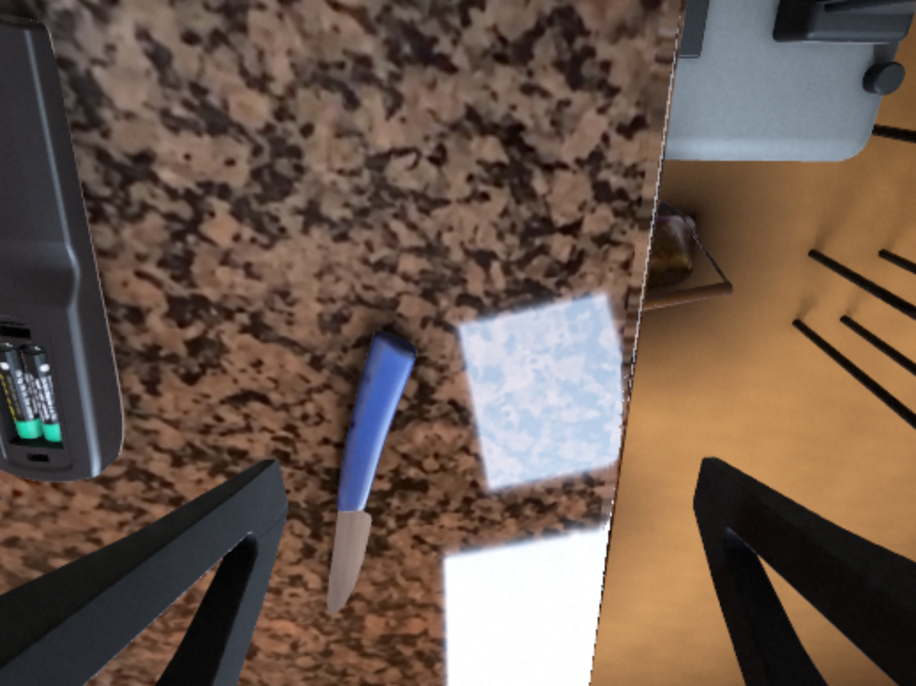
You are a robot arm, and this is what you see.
Please say distance from gripper finger tip until the blue handled knife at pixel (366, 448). Use a full sentence. The separation between the fingertips and the blue handled knife measures 154 mm.
Could you estimate how far the spot at pixel (9, 131) is from the fingertips of the gripper? Use a full sentence. From the end effector fingertips to the spot at pixel (9, 131) it is 200 mm.
What 3D move, in the hand's own frame, puts the fingertips on the spot at pixel (50, 152)? Use a full sentence. My fingers reach the spot at pixel (50, 152) once I move 153 mm to the left, 53 mm up and 105 mm forward.
Tell me how much farther the gripper must advance to line up with the spot at pixel (75, 434). Use a full sentence. The approach-axis offset between the TCP and the spot at pixel (75, 434) is 93 mm.
Tell me the sideways distance I'd have to cover to line up with the spot at pixel (75, 434). Use a full sentence. The lateral move that lines the hand up with the spot at pixel (75, 434) is 176 mm to the left.
